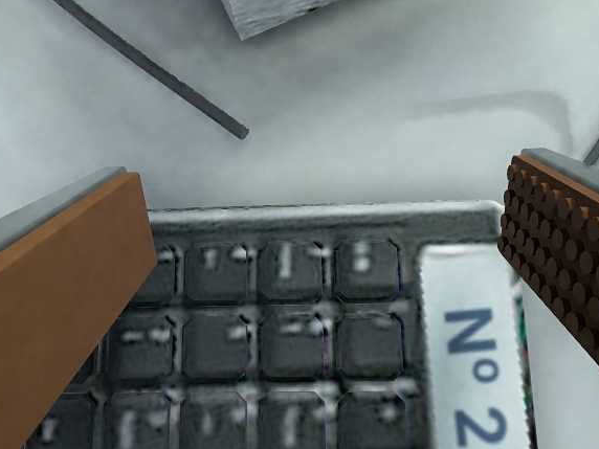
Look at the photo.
Which one is closer to the lens, pixel (x=13, y=307) or pixel (x=276, y=242), in this image?
pixel (x=13, y=307)
What is the depth value of pixel (x=357, y=130) in metres? Just the number.
0.140
What distance is there between pixel (x=86, y=288) and pixel (x=218, y=317) in metres? Just the number.
0.050
pixel (x=78, y=448) further than 0.056 metres from cam
(yes/no)
Yes.
